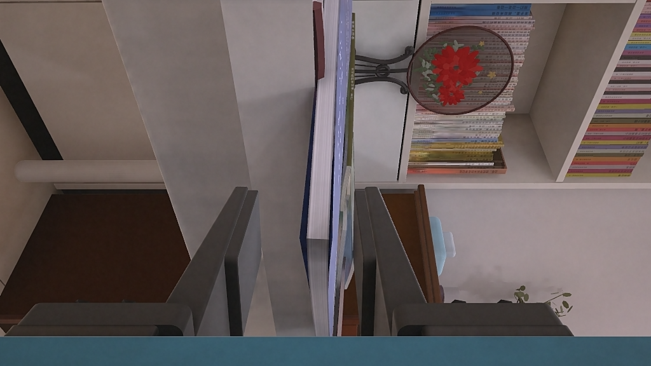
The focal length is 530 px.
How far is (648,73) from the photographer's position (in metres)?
1.171

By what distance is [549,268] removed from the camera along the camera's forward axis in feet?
5.699

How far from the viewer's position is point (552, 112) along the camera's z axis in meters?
1.428

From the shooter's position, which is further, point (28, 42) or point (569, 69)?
point (569, 69)

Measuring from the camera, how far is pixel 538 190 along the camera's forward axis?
1.456m

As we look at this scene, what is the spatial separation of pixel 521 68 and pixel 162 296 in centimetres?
112.5

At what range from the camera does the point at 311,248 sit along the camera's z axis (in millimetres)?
155

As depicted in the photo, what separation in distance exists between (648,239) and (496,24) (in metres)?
0.964

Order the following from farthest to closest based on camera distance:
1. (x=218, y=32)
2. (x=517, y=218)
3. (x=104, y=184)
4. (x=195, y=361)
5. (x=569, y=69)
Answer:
(x=517, y=218) > (x=104, y=184) > (x=569, y=69) > (x=218, y=32) > (x=195, y=361)

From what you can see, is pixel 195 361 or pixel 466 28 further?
pixel 466 28

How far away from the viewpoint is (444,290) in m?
1.634

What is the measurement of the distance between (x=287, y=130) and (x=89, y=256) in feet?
4.029

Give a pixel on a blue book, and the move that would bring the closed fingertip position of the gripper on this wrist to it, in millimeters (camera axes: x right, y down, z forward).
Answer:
(322,250), offset (5, 8, -5)

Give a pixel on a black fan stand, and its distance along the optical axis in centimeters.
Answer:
(383,63), 111.0 centimeters

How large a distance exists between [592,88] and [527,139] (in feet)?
1.087

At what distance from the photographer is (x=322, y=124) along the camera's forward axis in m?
0.174

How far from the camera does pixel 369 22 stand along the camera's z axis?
1.070 meters

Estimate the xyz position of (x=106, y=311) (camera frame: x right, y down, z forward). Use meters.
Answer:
(-0.036, 0.021, 0.087)

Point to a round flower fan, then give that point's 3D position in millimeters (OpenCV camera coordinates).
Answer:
(458, 74), at (283, -231, 1127)

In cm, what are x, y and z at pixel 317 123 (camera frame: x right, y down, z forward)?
(-0.3, -2.0, 17.4)
